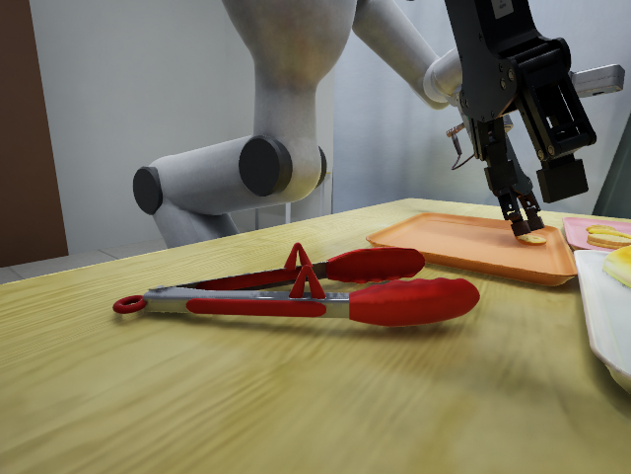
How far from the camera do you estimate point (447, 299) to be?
0.211m

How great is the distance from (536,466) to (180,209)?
2.365 ft

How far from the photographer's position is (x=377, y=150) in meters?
1.104

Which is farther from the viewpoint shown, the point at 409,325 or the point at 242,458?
the point at 409,325

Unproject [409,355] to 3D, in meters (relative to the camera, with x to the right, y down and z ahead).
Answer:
(0.055, 0.069, 0.187)

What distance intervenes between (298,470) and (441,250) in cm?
34.0

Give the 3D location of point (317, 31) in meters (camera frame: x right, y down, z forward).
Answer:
(0.004, -0.315, 0.490)

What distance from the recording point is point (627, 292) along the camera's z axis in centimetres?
28.4

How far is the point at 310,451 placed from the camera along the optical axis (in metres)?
0.124

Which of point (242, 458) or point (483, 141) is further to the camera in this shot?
point (483, 141)

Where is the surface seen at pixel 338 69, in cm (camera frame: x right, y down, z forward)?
(8.1, -58.2, 111.5)

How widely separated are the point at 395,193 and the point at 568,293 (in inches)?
33.72

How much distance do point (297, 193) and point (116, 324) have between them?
40.8cm

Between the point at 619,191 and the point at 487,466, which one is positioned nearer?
the point at 487,466

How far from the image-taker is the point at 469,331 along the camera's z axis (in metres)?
0.217

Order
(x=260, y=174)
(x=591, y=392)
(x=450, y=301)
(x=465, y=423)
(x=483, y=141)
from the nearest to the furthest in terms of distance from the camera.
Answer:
(x=465, y=423), (x=591, y=392), (x=450, y=301), (x=483, y=141), (x=260, y=174)

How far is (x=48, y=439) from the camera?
125 mm

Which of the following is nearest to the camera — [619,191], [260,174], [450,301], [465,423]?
[465,423]

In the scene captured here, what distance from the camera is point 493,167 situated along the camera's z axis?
24.0 cm

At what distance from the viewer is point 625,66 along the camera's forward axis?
70.1 cm

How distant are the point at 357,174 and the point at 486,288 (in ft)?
3.036

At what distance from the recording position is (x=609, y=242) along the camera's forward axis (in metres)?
0.435

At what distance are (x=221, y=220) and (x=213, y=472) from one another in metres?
0.666
